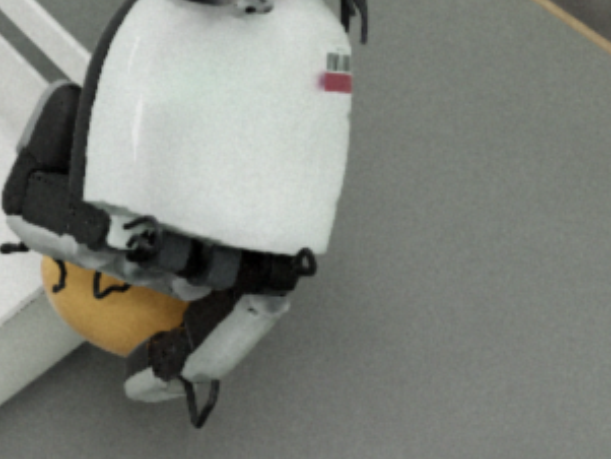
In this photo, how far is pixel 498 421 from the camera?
169.8 centimetres

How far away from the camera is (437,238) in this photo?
68.56 inches

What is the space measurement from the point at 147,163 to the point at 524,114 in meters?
0.366

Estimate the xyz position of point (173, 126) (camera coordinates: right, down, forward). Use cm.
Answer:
(-4.3, -3.3, 143.8)

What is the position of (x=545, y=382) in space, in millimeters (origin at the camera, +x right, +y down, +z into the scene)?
(92, 59, 1707)

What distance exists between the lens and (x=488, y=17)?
1796mm

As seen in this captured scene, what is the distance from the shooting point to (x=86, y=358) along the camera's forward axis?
5.621ft

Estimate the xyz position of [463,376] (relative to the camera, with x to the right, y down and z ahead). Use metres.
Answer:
(0.061, 0.057, 1.709)

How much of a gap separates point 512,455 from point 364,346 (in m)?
0.074

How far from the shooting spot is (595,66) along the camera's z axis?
1.784 metres

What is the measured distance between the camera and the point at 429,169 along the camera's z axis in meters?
1.758

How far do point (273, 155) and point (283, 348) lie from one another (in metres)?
0.269

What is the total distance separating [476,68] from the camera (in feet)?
5.851

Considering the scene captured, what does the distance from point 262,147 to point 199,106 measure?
0.027 m

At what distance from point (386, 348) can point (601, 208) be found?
4.20 inches

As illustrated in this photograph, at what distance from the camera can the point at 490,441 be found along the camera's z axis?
5.557ft

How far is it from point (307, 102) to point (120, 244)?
0.079 meters

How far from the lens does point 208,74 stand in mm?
1443
